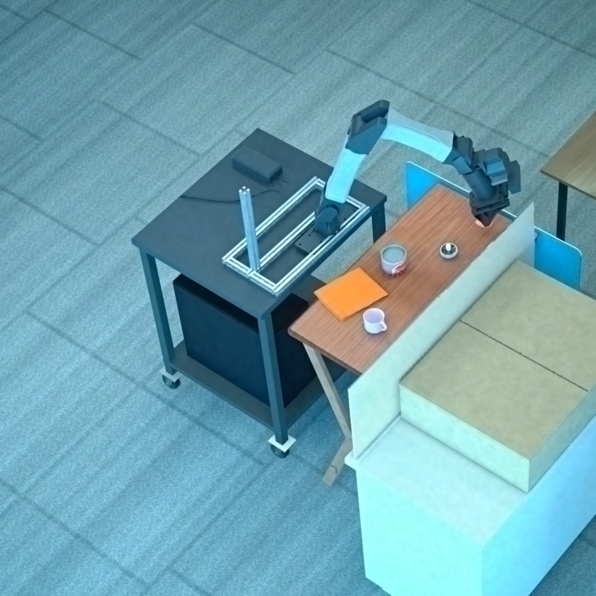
[request] Can you tell how far the orange cloth seen at x=340, y=302 is from the camera (meters)? Number only.
[reply] 4.36
[request] Can you tell how far the shipping box seen at x=496, y=379 is from the camera (meters)? Number only.
[reply] 4.13
[request] Can you tell how far the point at x=379, y=11 is from the camera (meters)? Number only.
[reply] 6.18
[request] Can you tell how far the point at x=33, y=363 is from the camera (meters)? Number only.
[reply] 5.22
[request] Can you tell how far the point at x=199, y=394 is from the camera (meters)? Number only.
[reply] 5.10
[request] Can you tell how far the light purple cup seen at x=370, y=317 is from the camera (meters)? Number only.
[reply] 4.31
[request] Camera distance of the point at x=488, y=214 (meters)? Number only.
[reply] 4.41
[request] What depth does the camera see the point at x=208, y=325 at (meters)? Number only.
[reply] 4.78
